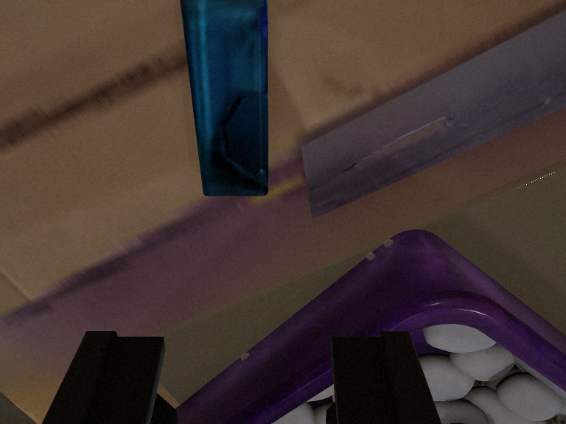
**Question:** So how far away from us is the pebble at pixel 534,397 in this picture?
**Answer:** About 23.3 centimeters.

**Question:** Does the blue lighter at pixel 241,40 appear deeper in the image than the flat grey strip at pixel 332,172?
**Answer:** no

**Question:** Would you say the spot at pixel 413,256 is behind the spot at pixel 360,349, depth-wise, from the camera's view?
**Answer:** yes

**Question:** Distance from camera: which is greater, the spot at pixel 441,92 or the spot at pixel 362,274?
**Answer:** The spot at pixel 362,274 is deeper.

**Question:** Can you tell if the spot at pixel 417,144 is closer to the camera than the spot at pixel 545,419?
**Answer:** yes

**Question:** What's the camera's distance to the spot at pixel 65,401?
**Answer:** I'd estimate 8.0 centimeters.

**Question:** Tell me the distance between the pebble at pixel 534,397 and the flat grey strip at pixel 332,172.
**Answer:** Close to 12.6 centimeters.

